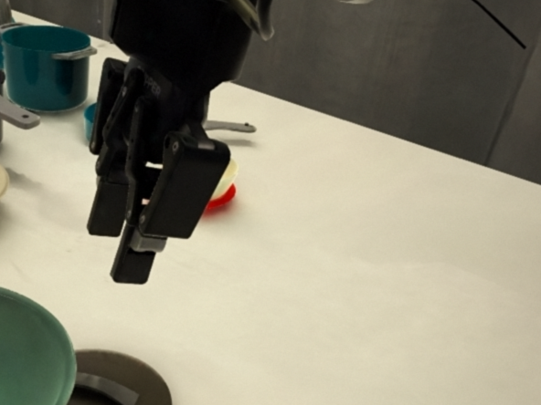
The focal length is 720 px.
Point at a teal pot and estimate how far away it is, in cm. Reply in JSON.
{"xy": [53, 78], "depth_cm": 90.2}
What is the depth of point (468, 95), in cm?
110.5
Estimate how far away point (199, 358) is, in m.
0.558
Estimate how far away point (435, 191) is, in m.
0.841
